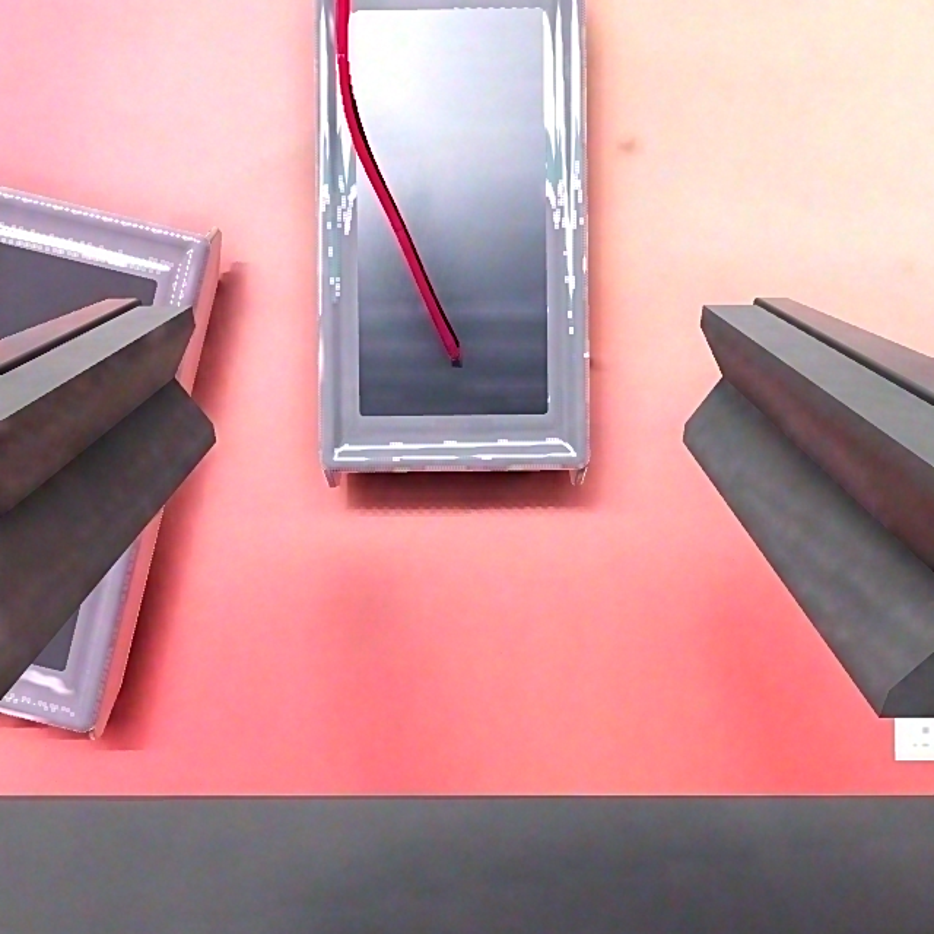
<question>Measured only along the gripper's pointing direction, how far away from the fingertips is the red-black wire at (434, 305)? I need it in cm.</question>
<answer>3.0 cm</answer>
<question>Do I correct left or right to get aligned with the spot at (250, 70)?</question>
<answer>left</answer>
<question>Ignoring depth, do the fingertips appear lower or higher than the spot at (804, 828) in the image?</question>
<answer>higher</answer>
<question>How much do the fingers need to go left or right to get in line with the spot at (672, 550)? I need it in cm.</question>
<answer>right: 5.1 cm</answer>
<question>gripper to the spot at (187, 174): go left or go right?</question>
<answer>left</answer>
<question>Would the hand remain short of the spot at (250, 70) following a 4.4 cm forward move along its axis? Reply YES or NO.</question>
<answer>YES</answer>
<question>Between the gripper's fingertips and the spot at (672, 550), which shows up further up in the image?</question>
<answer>the gripper's fingertips</answer>
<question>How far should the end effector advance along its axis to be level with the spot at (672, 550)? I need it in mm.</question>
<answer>29 mm</answer>
